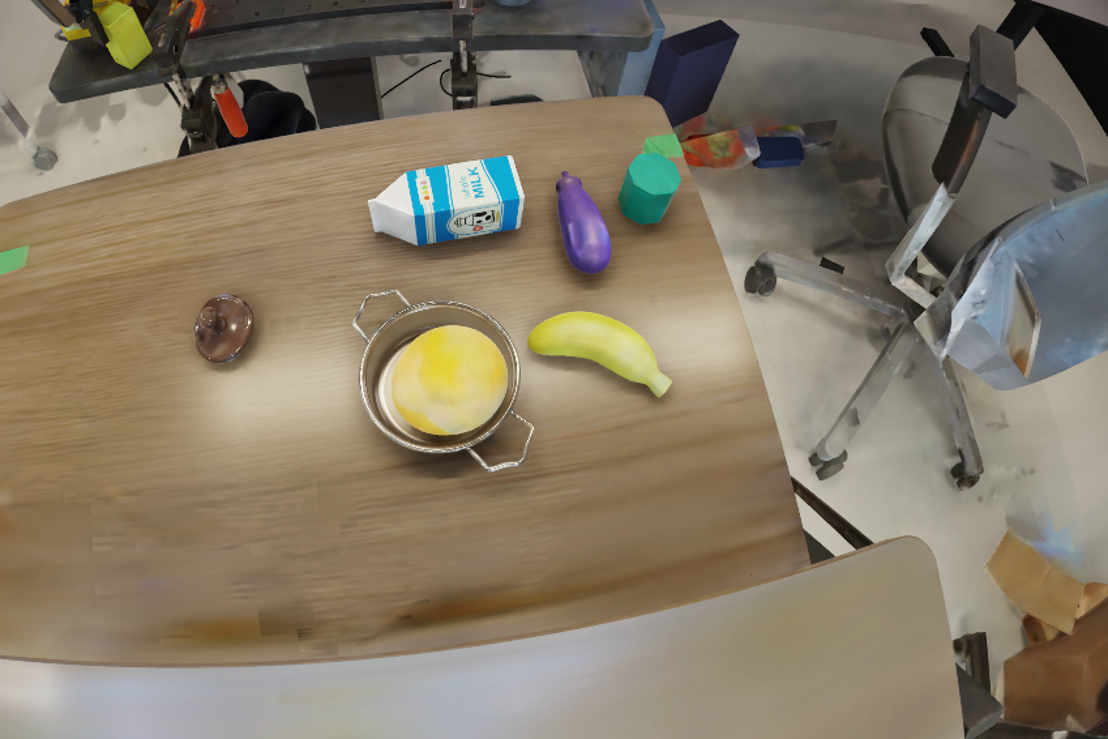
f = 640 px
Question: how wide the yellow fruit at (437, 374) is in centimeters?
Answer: 6.7 cm

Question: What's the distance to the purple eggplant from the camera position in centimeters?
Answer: 42.1 cm

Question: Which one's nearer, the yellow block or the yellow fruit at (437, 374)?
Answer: the yellow fruit

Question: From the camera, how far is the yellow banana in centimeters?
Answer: 39.7 cm

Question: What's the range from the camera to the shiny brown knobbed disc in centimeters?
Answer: 40.9 cm

